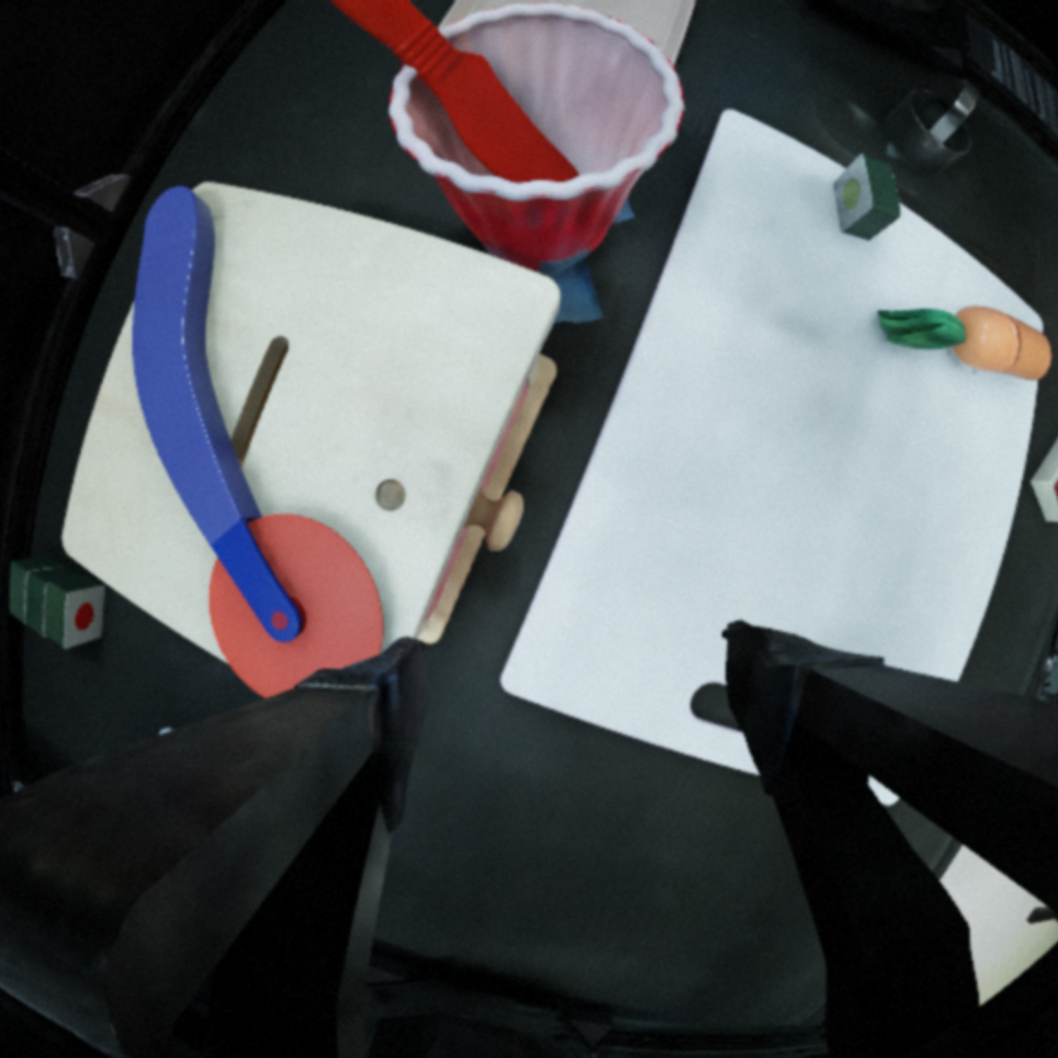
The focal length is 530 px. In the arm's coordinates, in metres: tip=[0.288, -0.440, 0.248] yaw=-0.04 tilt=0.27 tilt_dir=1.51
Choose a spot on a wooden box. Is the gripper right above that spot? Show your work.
Wooden box: at (399, 460)
Going straight down, the gripper lands at: (551, 551)
Gap right in the image ≈ -0.046 m
Gap up in the image ≈ 0.037 m
Image right, in the arm's axes = (cos(yaw), sin(yaw)) = (cos(-0.04), sin(-0.04)) = (0.999, -0.040)
Image up, in the arm's axes = (-sin(yaw), cos(yaw)) = (0.040, 0.999)
Move = gap right × image right + gap up × image up = -0.046 × (0.999, -0.040) + 0.037 × (0.040, 0.999) = (-0.044, 0.039) m
New position = tip + move = (0.288, -0.440) + (-0.044, 0.039) = (0.244, -0.401) m
Distance to move = √((-0.044)² + 0.039²) = 0.059 m
Lined up (within 0.02 m)? 0.059 ≥ 0.02, so no
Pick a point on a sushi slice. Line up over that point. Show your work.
Sushi slice: at (37, 618)
Going straight down, the gripper lands at: (551, 551)
Gap right in the image ≈ -0.318 m
Gap up in the image ≈ -0.042 m
Image right, in the arm's axes = (cos(yaw), sin(yaw)) = (cos(-0.04), sin(-0.04)) = (0.999, -0.040)
Image up, in the arm's axes = (-sin(yaw), cos(yaw)) = (0.040, 0.999)
Move = gap right × image right + gap up × image up = -0.318 × (0.999, -0.040) + (-0.042) × (0.040, 0.999) = (-0.319, -0.029) m
New position = tip + move = (0.288, -0.440) + (-0.319, -0.029) = (-0.031, -0.469) m
Distance to move = √((-0.319)² + (-0.029)²) = 0.320 m
Lined up before moving (within 0.02 m)? 0.320 ≥ 0.02, so no
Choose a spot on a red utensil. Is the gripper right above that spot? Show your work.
Red utensil: at (478, 103)
Going straight down, the gripper lands at: (551, 551)
Gap right in the image ≈ -0.029 m
Gap up in the image ≈ 0.182 m
Image right, in the arm's axes = (cos(yaw), sin(yaw)) = (cos(-0.04), sin(-0.04)) = (0.999, -0.040)
Image up, in the arm's axes = (-sin(yaw), cos(yaw)) = (0.040, 0.999)
Move = gap right × image right + gap up × image up = -0.029 × (0.999, -0.040) + 0.182 × (0.040, 0.999) = (-0.022, 0.183) m
New position = tip + move = (0.288, -0.440) + (-0.022, 0.183) = (0.266, -0.257) m
Distance to move = √((-0.022)² + 0.183²) = 0.184 m
Lined up (within 0.02 m)? 0.184 ≥ 0.02, so no
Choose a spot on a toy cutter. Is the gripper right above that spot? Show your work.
Toy cutter: at (292, 601)
Going straight down, the gripper lands at: (551, 551)
Gap right in the image ≈ -0.075 m
Gap up in the image ≈ -0.002 m
Image right, in the arm's axes = (cos(yaw), sin(yaw)) = (cos(-0.04), sin(-0.04)) = (0.999, -0.040)
Image up, in the arm's axes = (-sin(yaw), cos(yaw)) = (0.040, 0.999)
Move = gap right × image right + gap up × image up = -0.075 × (0.999, -0.040) + (-0.002) × (0.040, 0.999) = (-0.075, 0.001) m
New position = tip + move = (0.288, -0.440) + (-0.075, 0.001) = (0.213, -0.439) m
Distance to move = √((-0.075)² + 0.001²) = 0.075 m
Lined up (within 0.02 m)? 0.075 ≥ 0.02, so no
